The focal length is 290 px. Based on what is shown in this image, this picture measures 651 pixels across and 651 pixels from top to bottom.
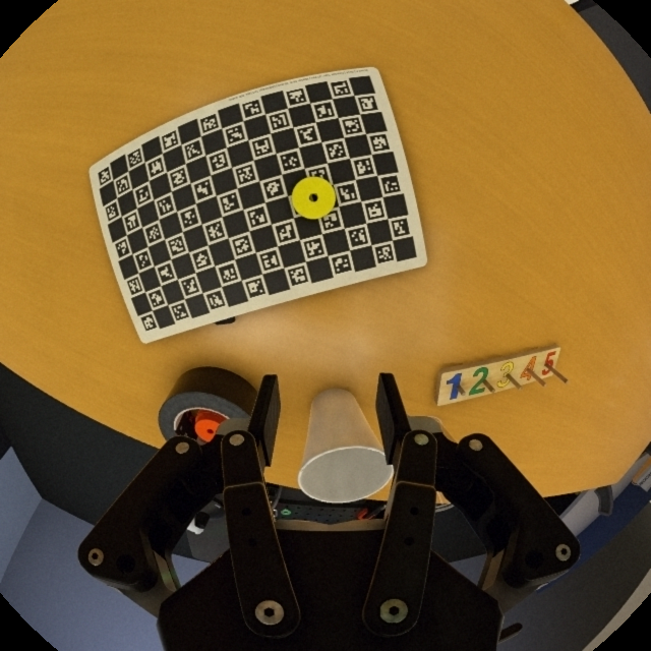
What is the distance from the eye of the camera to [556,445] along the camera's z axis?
0.458 metres

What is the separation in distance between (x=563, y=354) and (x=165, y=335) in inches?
21.46

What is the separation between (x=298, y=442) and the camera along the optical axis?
358mm

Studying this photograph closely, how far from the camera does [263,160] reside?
21.6cm

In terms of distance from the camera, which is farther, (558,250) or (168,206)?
(558,250)

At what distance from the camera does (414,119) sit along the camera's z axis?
0.217 meters

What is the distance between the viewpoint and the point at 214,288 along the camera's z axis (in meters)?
0.251

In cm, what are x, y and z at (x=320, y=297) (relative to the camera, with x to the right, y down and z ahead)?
(-0.4, -2.7, 28.2)

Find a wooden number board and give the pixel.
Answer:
[485,380]

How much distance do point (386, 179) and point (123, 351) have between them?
336 mm

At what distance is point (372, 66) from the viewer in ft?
0.631

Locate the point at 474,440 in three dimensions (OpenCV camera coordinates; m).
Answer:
(0.050, 0.039, 0.083)

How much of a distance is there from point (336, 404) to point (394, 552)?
0.244 meters

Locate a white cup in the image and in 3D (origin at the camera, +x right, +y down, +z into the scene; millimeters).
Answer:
(360, 472), at (37, 156, 279)

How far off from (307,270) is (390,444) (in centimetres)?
18.2

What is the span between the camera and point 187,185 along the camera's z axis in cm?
21.7

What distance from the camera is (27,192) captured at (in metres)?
0.189

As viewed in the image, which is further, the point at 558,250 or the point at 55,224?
the point at 558,250

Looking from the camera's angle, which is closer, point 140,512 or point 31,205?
point 140,512
